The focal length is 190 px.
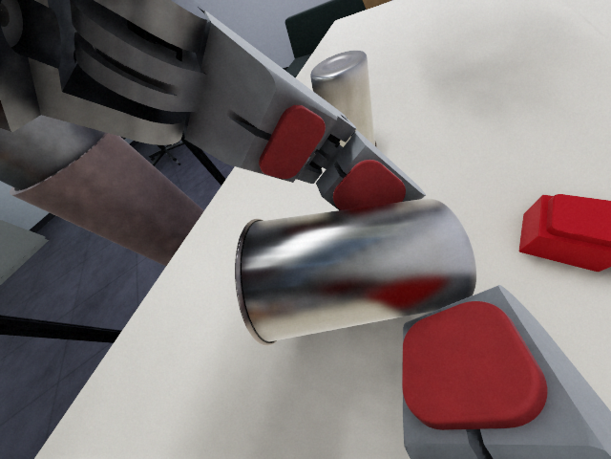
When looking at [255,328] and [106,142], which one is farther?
[106,142]

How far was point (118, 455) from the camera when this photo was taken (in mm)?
123

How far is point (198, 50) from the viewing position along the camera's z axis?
0.06 meters

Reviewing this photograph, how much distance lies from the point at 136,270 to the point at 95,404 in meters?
1.68

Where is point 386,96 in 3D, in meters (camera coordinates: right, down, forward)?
(0.110, -0.182, 0.263)

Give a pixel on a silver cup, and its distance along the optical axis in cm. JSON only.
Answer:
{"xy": [307, 293], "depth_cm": 6.8}

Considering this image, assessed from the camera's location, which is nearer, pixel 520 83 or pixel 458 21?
pixel 520 83

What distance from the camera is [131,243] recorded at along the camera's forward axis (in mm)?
357

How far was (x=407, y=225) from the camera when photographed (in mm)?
69

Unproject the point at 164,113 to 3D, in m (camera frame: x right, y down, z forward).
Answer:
(-0.047, -0.039, 0.064)

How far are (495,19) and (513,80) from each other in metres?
0.19

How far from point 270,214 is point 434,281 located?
0.535ft

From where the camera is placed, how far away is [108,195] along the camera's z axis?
29.3 cm

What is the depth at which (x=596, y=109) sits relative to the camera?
0.517 ft

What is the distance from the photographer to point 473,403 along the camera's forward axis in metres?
0.04

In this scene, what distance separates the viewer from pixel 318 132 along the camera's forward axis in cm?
7.9

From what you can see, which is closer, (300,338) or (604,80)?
(300,338)

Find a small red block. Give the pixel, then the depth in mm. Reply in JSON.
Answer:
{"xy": [556, 226], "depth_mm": 100}

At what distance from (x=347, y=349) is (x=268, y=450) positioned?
6.6 cm
